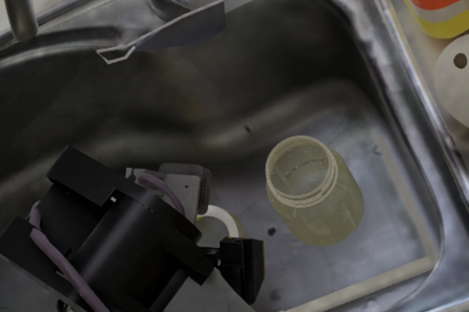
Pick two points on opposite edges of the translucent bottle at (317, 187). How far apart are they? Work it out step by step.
Real span ≈ 7.3 cm
Edges: (277, 211), (349, 169)
Apparent span = √((349 - 277)² + (211 - 169)²) = 83 px
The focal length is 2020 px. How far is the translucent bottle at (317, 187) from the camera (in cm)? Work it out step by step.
Depth = focal length × real span / apparent span = 2020 × 7.3 / 83 = 177.7 cm
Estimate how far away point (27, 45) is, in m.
1.789
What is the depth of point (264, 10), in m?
1.749
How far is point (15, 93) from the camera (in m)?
1.829
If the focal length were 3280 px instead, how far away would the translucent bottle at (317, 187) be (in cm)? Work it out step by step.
Depth = focal length × real span / apparent span = 3280 × 7.3 / 83 = 288.5 cm
